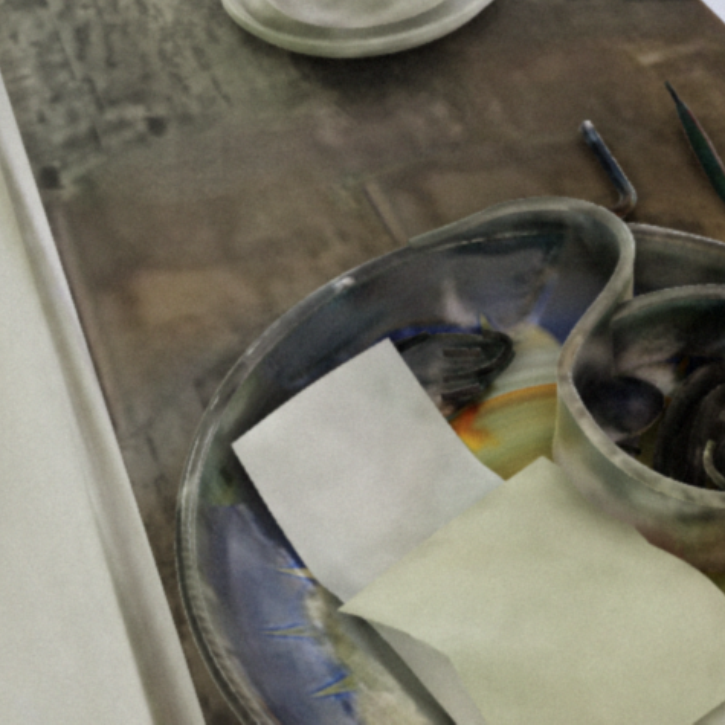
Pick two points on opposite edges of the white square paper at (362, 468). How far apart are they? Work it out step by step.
Real span ≈ 7.3 cm
Endpoints: (303, 390), (421, 544)
Span in pixels = √((421 - 303)² + (544 - 390)²) = 194 px
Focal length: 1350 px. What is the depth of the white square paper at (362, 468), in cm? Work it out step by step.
Depth = focal length · real span / span in pixels = 1350 · 7.3 / 194 = 50.8 cm
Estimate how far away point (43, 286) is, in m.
0.684
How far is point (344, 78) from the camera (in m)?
0.705
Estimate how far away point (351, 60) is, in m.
0.715
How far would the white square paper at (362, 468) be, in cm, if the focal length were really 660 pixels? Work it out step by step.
Depth = focal length · real span / span in pixels = 660 · 7.3 / 194 = 24.8 cm
